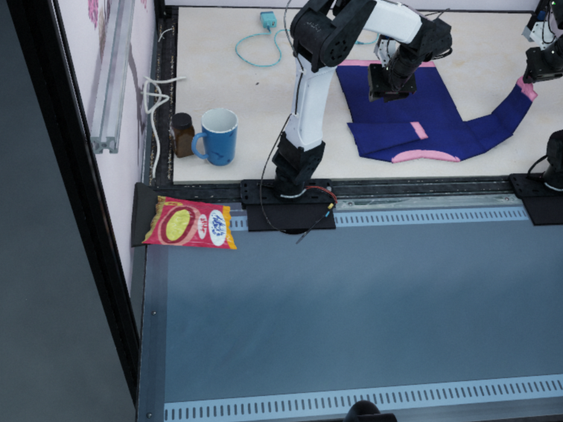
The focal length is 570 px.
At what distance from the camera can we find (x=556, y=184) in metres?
1.261

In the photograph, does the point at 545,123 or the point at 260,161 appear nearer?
the point at 260,161

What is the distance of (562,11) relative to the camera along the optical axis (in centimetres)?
116.9

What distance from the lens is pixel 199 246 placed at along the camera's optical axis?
3.668 ft

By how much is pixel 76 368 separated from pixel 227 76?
3.247ft

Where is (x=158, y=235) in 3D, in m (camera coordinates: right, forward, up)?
(-0.239, 1.118, -0.048)

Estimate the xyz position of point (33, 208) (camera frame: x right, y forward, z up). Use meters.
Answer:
(-0.920, 2.127, 0.011)

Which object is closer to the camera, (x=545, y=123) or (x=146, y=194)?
(x=146, y=194)

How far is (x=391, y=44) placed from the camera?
1.259m

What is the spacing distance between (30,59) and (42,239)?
5.112ft

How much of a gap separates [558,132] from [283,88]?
65.7 centimetres

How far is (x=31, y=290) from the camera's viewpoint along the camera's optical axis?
190.2 centimetres

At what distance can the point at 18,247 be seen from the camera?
2.010 metres

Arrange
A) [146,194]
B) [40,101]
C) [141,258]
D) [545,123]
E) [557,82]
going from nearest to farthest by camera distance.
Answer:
1. [40,101]
2. [146,194]
3. [545,123]
4. [557,82]
5. [141,258]

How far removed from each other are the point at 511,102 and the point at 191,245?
84.5cm

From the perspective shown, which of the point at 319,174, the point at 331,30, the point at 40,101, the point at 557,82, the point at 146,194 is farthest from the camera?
the point at 557,82

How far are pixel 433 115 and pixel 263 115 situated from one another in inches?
16.76

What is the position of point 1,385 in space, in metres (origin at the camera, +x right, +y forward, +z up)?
(-0.824, 1.691, -0.513)

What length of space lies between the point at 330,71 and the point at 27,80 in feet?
6.736

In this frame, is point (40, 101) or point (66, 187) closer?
point (40, 101)

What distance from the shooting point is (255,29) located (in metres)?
1.642

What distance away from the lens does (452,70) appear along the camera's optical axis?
158.4 cm

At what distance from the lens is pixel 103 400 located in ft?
5.527
